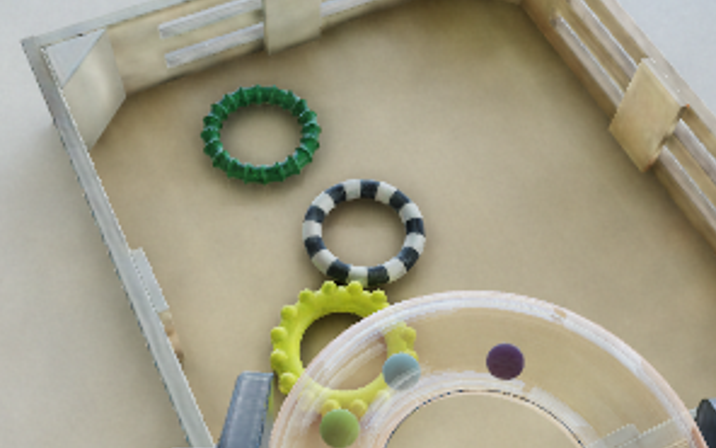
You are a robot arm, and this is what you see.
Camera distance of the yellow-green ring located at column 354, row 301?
0.381 m
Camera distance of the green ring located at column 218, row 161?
0.424 m
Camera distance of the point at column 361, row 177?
0.432 m
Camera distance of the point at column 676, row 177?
0.429 m
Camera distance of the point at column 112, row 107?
0.442 m
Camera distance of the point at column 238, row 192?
0.423 m
